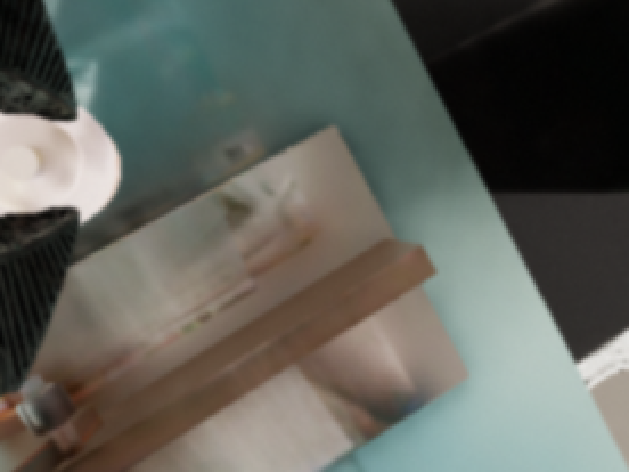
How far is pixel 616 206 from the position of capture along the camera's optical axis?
2.964ft

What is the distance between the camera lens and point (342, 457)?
41.8 centimetres

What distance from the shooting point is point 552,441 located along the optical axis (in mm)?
449

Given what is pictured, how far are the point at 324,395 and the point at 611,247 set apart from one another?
586 millimetres

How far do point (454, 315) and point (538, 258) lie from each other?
1.588 feet

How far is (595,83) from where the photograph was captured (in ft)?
1.823

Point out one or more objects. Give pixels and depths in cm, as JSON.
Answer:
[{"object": "brown angled metal bracket", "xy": [194, 327], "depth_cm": 40.2}]

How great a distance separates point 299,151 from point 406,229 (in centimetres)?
6.8

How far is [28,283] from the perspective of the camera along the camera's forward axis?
6.55 inches

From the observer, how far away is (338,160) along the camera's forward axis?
1.346 ft

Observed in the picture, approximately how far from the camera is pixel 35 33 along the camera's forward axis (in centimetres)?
16.9

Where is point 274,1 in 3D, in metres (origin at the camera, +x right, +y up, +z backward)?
(-0.019, 0.112, -0.410)

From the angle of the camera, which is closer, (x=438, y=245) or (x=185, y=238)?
(x=185, y=238)

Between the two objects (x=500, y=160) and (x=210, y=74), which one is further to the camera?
(x=500, y=160)

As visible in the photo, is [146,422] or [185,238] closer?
[146,422]

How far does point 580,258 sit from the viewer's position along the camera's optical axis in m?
0.899

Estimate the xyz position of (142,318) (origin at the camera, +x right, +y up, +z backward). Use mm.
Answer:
(-77, -37, -398)
